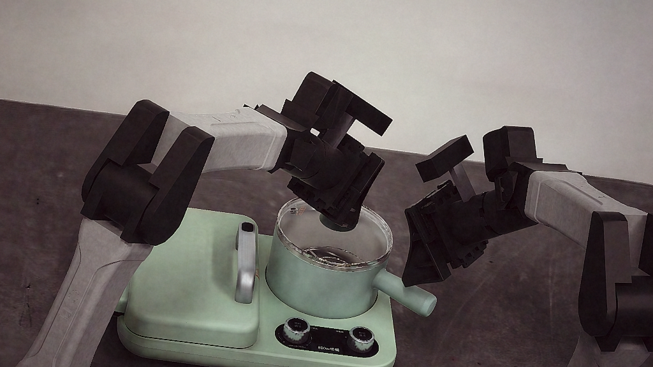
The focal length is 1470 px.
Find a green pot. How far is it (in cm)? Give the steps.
Pixel: (324, 295)
Endpoints: (267, 262), (436, 299)
Span in pixels = √((436 − 267)² + (299 − 262)²) = 173 px
Physical span ≈ 22.8 cm
Depth = focal length × physical span ÷ span in pixels = 1470 × 22.8 ÷ 173 = 193.7 cm
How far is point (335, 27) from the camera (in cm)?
230.0
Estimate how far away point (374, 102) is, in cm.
238.4
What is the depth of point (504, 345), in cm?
204.7
